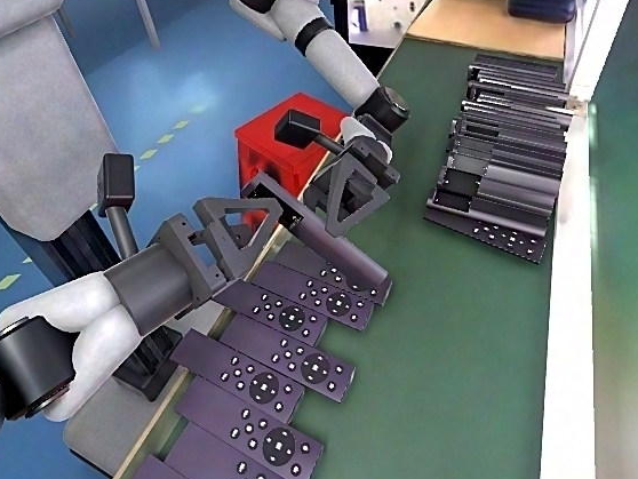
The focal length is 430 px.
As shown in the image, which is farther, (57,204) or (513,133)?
(513,133)

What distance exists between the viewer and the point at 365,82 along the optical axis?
57.8cm

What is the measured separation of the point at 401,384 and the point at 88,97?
55.5 cm

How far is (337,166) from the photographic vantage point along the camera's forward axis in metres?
0.444

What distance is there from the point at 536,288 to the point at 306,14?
1.643ft

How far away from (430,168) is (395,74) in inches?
13.27

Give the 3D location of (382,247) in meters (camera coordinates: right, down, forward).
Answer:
(0.101, -0.005, 0.658)

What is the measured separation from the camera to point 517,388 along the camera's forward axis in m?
0.526

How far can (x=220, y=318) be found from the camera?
610 millimetres

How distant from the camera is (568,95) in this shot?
787mm

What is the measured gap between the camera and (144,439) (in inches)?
20.83

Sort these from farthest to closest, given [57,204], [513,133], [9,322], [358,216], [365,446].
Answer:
[513,133] > [57,204] > [365,446] > [358,216] > [9,322]

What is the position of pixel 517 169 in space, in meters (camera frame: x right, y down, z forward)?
(0.316, -0.124, 0.660)

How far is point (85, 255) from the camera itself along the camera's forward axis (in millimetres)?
828

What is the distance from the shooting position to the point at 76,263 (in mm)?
808

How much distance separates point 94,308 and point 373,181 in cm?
27.9

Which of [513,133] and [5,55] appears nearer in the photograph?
[5,55]
